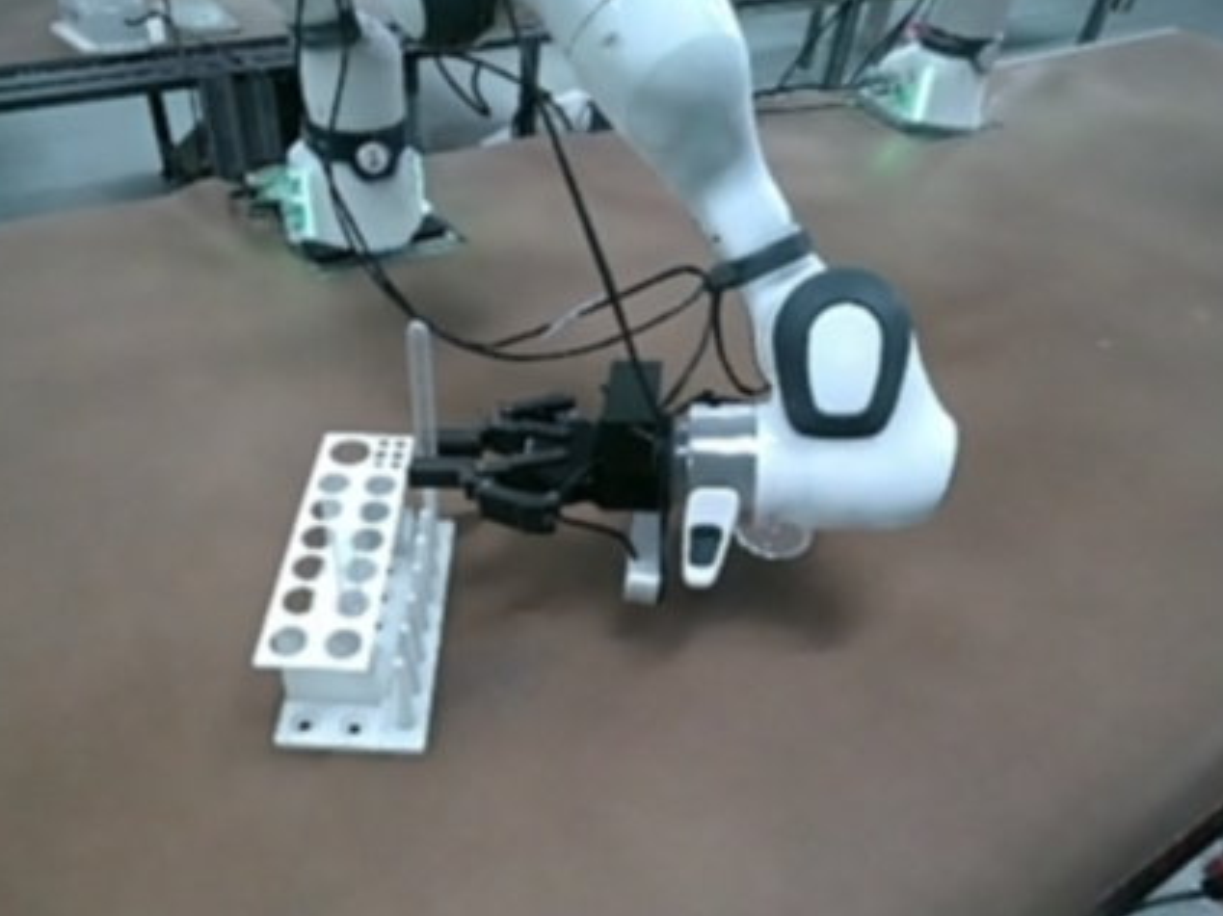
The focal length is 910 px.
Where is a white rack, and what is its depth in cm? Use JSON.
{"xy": [333, 674], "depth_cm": 62.1}
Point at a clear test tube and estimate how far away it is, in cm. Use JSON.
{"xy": [426, 417], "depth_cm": 66.0}
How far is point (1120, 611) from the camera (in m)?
0.760
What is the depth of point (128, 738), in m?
0.621
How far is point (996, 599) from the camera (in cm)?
76.1
